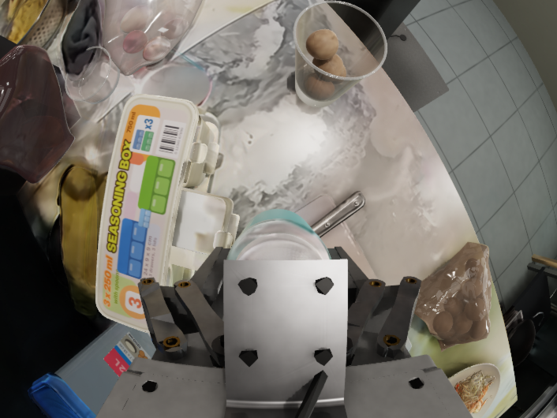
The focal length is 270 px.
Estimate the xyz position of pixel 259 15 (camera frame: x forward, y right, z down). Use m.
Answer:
(0.320, -0.026, -0.274)

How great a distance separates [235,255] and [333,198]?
0.715ft

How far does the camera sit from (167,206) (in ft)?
0.810

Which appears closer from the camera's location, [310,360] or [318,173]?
[310,360]

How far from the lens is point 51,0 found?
0.775ft

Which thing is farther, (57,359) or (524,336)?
(524,336)

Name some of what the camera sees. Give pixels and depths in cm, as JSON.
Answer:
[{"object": "teal bottle", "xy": [263, 225], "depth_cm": 15.2}, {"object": "tall clear cup", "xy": [368, 41], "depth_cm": 22.8}, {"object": "translucent reddish-brown bag", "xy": [20, 95], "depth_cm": 16.4}]

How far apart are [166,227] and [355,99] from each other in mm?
280

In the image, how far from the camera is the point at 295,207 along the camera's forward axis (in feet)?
1.122

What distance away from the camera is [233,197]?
1.109 ft

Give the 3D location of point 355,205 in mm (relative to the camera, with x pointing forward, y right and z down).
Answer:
(325, 94, -4)

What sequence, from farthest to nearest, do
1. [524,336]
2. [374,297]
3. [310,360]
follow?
[524,336]
[374,297]
[310,360]

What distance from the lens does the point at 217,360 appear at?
0.245 feet

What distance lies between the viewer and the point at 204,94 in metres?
0.326

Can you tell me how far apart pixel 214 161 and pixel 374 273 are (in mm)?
255

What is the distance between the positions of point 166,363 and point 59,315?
398 mm

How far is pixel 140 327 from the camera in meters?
0.255

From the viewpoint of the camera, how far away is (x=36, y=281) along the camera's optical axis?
0.290m
